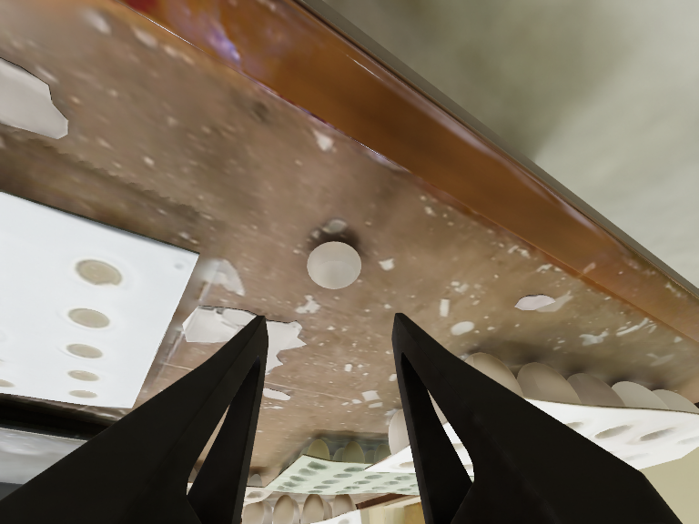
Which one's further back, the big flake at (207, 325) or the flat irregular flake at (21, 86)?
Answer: The big flake
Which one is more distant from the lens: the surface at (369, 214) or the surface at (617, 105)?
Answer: The surface at (617, 105)
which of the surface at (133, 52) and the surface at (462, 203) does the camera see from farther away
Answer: The surface at (462, 203)
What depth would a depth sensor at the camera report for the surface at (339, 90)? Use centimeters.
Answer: 9.4 centimetres
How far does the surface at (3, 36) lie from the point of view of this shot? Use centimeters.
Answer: 8.1 centimetres
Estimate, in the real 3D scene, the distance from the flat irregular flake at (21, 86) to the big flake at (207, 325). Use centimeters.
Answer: 12.5 centimetres
